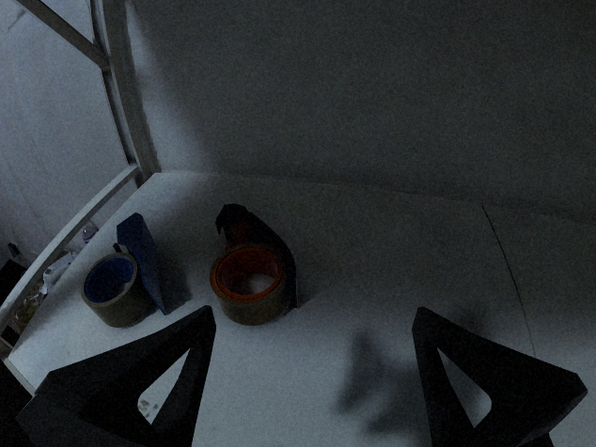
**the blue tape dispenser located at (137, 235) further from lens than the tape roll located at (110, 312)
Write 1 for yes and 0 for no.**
1

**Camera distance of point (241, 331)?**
roughly 11.1 inches

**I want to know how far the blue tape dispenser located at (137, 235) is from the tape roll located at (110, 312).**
roughly 4.2 inches

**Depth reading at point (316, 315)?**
roughly 11.7 inches

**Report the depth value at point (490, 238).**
roughly 14.8 inches

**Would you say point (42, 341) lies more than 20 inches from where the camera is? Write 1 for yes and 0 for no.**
0

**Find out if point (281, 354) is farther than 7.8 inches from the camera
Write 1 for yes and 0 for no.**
1

